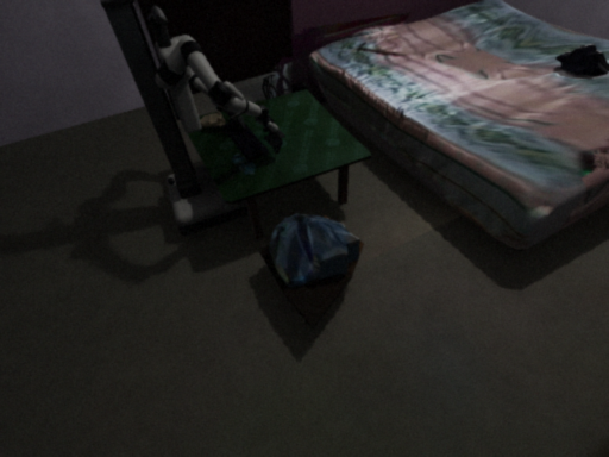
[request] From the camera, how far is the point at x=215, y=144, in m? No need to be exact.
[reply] 2.1
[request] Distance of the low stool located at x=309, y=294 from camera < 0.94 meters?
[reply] no
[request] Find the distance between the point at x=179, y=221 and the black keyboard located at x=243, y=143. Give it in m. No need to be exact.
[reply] 0.6
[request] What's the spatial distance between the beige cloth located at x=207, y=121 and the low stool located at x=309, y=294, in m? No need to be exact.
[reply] 1.3
